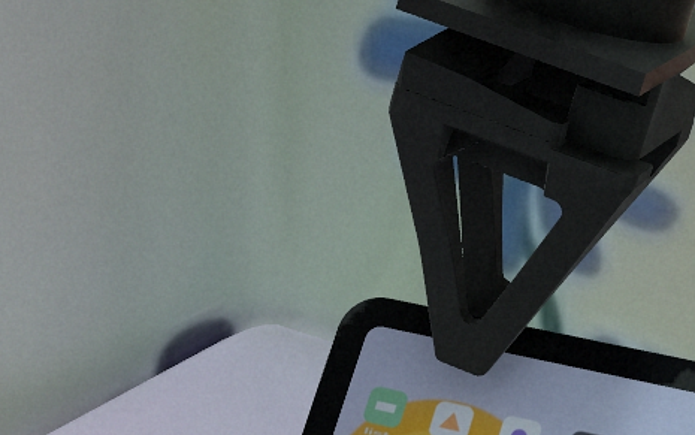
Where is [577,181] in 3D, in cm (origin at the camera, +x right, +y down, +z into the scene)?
(5.8, -0.9, 51.4)

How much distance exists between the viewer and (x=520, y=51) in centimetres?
50.0

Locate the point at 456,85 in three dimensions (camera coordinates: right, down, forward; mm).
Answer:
(28, -33, 521)

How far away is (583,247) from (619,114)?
0.036 meters

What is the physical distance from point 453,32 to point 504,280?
0.086 m

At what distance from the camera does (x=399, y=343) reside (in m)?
0.579

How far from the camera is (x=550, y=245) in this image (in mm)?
528

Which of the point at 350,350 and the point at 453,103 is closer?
the point at 453,103

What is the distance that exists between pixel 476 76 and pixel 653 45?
4.6cm

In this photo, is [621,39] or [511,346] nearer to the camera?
[621,39]

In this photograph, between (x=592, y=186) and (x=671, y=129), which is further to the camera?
(x=671, y=129)

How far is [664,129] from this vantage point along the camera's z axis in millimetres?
544

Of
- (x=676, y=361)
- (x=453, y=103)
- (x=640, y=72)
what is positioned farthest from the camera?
(x=676, y=361)

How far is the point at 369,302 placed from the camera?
0.586m

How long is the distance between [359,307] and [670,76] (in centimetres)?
12.0

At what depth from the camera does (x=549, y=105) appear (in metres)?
0.528

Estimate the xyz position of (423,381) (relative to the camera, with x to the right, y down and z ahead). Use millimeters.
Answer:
(21, 46, 572)

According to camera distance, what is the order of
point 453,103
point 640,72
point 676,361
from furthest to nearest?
point 676,361 > point 453,103 > point 640,72

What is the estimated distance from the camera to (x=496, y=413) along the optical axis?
0.562m

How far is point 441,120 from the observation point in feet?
1.717

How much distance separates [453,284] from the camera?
0.549 metres

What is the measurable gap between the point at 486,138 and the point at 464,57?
0.95 inches
